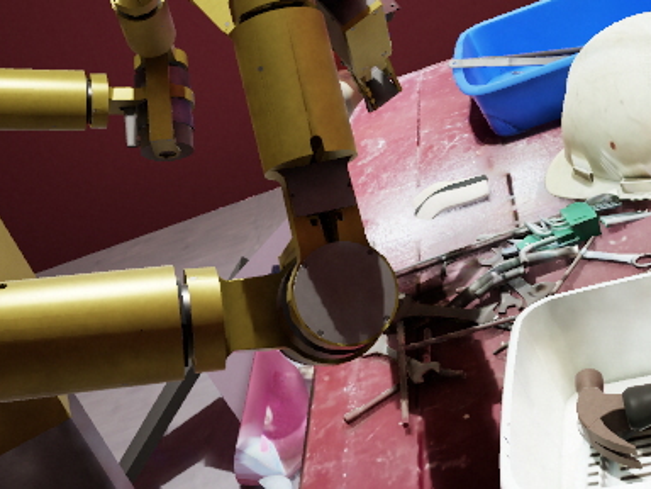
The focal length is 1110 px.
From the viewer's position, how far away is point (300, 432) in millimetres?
2705

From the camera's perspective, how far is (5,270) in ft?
3.792

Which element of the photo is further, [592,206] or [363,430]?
[592,206]

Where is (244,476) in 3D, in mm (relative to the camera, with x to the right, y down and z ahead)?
(-195, 560, 2690)

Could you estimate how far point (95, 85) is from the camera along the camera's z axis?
1503 millimetres

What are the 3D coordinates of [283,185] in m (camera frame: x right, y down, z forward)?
(-0.028, -0.040, 0.757)

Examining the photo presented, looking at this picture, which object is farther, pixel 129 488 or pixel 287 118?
pixel 129 488

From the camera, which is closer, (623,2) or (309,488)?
(309,488)

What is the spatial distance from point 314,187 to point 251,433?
1.897 m

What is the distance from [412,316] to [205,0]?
0.393 m

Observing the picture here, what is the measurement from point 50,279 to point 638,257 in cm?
59.0

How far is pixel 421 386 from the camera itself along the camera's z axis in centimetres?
105.3

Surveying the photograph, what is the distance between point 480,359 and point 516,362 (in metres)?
0.177

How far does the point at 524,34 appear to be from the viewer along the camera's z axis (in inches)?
63.21

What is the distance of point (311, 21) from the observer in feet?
2.477

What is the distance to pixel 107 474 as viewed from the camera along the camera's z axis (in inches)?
48.40

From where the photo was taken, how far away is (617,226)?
1155 millimetres
